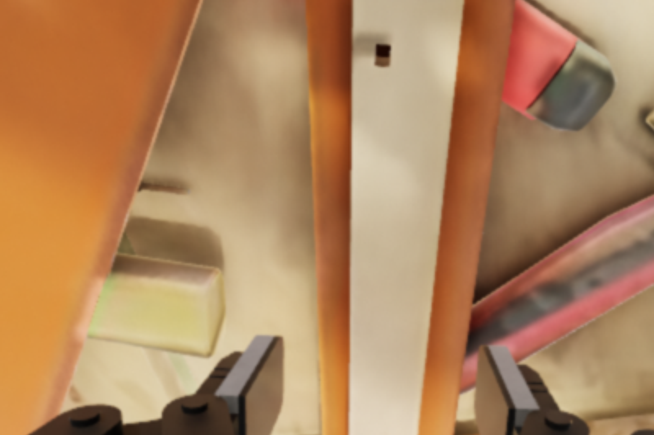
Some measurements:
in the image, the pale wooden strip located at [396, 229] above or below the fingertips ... Above.
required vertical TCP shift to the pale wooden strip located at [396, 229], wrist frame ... 32 millimetres up.
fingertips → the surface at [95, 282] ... 134 millimetres.
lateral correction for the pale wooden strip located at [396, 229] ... 5 millimetres to the right.
